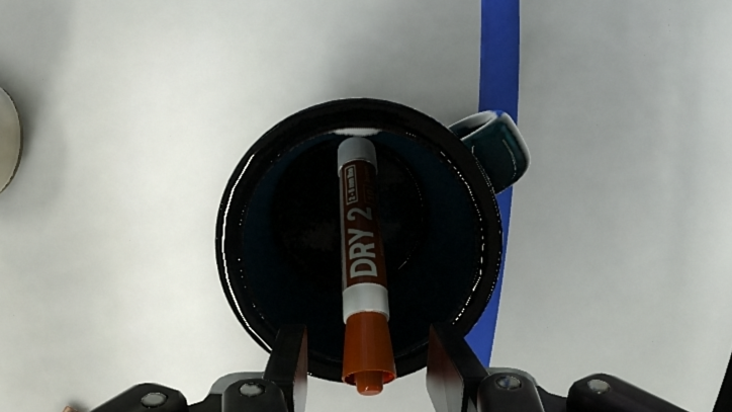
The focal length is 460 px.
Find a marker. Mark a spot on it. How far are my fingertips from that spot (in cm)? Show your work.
Where the fingertips would meet: at (367, 353), depth ≈ 13.1 cm
Marker: at (362, 157), depth ≈ 20.8 cm
Ahead = object depth - fingertip depth = 20.8 - 13.1 = 7.7 cm
Right of the fingertips ≈ 0.3 cm
Down from the fingertips ≈ -6.7 cm
Total distance = √(ahead² + right² + down²) = √(7.7² + 0.3² + (-6.7)²) = 10.2 cm
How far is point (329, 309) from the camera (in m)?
0.214
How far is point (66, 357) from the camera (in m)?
0.262
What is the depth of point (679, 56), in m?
0.237
